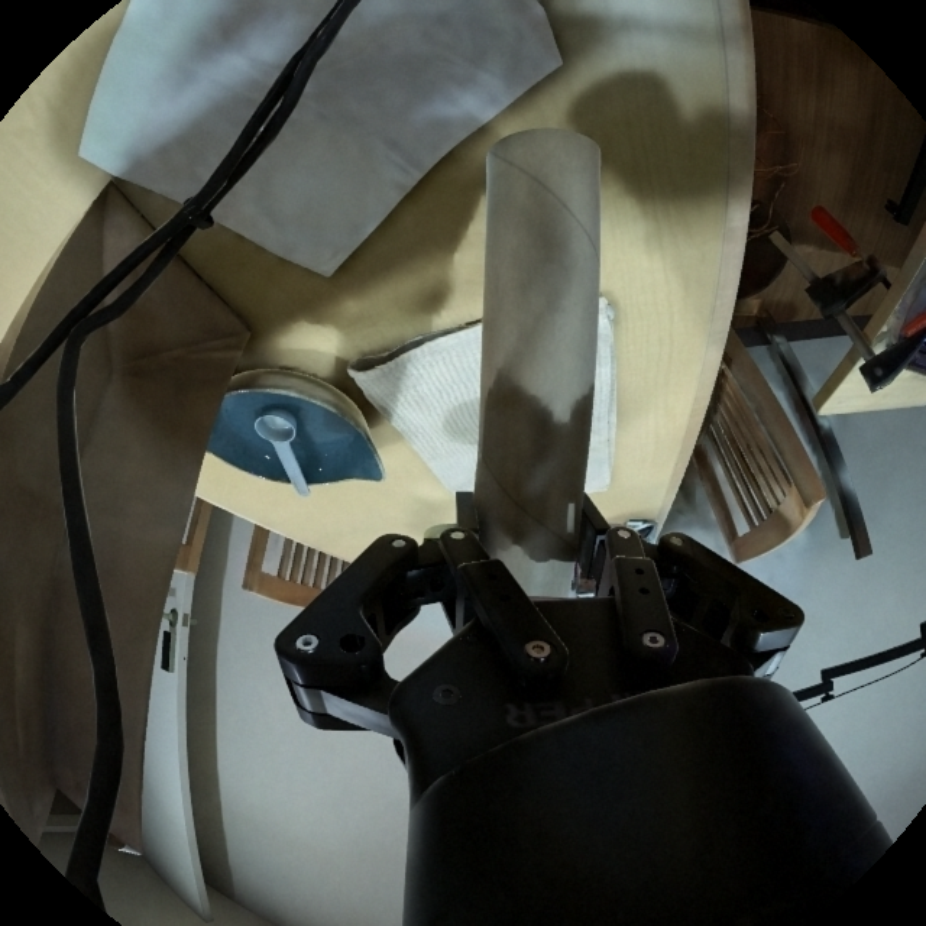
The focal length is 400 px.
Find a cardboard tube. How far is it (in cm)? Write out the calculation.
Position in the image: (508, 501)
Opposite edges: (480, 359), (596, 364)
Size in pixels = √((596 - 480)² + (364 - 359)²) = 116 px
Actual size ≈ 4.0 cm
Distance from the camera = focal length · actual size / size in pixels = 400 · 4.0 / 116 = 13.8 cm
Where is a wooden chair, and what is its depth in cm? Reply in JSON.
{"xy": [732, 415], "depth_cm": 68.3}
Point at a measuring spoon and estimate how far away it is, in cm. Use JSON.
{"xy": [275, 430], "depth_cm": 36.9}
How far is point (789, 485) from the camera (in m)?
0.508
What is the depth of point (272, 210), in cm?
18.1
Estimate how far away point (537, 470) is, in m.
0.129
